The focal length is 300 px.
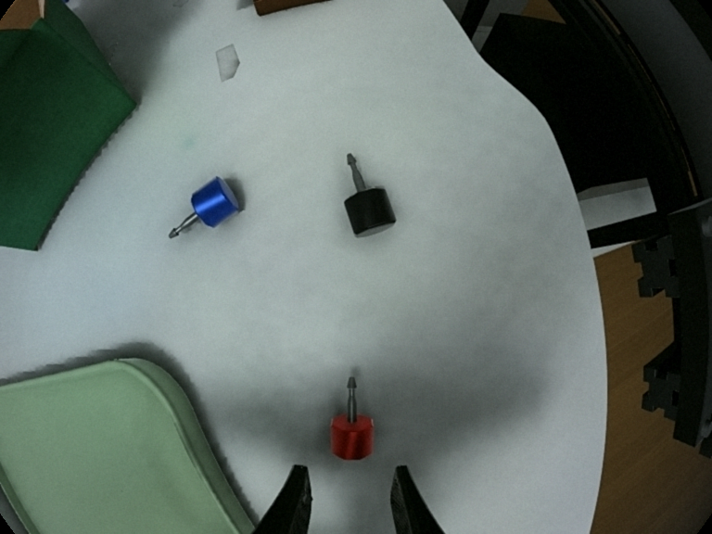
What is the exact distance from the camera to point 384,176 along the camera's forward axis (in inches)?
4.97

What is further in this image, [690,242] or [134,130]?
[134,130]

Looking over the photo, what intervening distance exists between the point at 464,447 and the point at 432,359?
0.165 ft

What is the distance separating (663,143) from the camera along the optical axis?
121mm

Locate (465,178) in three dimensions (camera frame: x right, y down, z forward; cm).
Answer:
(5.0, -4.1, 12.7)

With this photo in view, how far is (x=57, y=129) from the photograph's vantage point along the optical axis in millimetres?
88

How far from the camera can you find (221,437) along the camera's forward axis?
0.118 metres

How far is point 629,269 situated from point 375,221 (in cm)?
138.1

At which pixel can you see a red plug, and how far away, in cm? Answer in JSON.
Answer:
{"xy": [360, 426], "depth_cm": 10.5}

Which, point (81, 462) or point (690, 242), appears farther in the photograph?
point (81, 462)

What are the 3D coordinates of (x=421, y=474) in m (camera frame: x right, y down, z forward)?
(0.031, 0.099, 0.117)

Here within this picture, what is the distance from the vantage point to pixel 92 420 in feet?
0.374

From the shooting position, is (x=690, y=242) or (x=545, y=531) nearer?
(x=690, y=242)

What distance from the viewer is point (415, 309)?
123 mm

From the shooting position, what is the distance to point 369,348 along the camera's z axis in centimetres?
12.1

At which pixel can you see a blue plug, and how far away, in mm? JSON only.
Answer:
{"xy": [206, 205], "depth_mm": 107}

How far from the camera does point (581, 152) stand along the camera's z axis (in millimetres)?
379

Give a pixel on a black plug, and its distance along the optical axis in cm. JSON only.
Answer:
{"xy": [375, 202], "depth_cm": 10.8}

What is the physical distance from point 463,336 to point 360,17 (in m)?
0.184

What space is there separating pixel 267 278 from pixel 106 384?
0.118 meters
